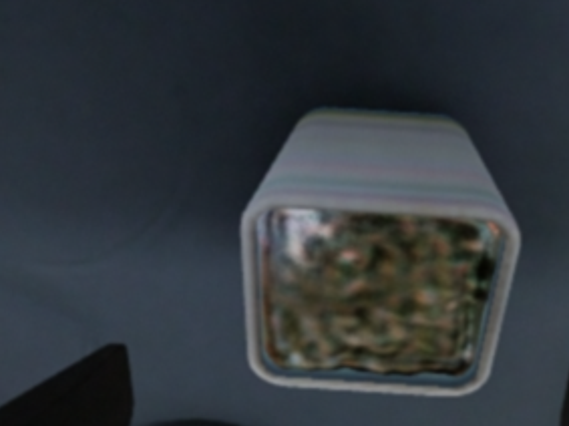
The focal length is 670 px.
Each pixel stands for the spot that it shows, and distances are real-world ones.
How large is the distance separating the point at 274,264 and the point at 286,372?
2.8 cm

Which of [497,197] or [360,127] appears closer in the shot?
[497,197]

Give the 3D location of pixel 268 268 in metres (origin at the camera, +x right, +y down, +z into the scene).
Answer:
(-0.002, 0.010, 0.130)

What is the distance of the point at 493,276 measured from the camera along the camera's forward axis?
0.123 metres

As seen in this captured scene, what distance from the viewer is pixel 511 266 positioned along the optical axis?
0.382 ft

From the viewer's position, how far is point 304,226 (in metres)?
0.122

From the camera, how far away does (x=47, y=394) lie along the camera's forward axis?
0.303 ft

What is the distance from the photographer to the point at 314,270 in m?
0.128

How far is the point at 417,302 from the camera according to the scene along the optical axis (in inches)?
5.10

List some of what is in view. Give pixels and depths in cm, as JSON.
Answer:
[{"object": "square white pot", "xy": [346, 254], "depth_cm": 12.4}]

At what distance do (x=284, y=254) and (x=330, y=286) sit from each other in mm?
11

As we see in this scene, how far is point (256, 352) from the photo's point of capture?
13.9 cm

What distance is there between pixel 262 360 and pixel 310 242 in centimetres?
3.2

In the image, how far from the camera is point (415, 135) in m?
0.136

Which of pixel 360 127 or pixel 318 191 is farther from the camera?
pixel 360 127

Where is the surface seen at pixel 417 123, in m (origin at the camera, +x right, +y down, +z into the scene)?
(0.029, -0.019, 0.141)
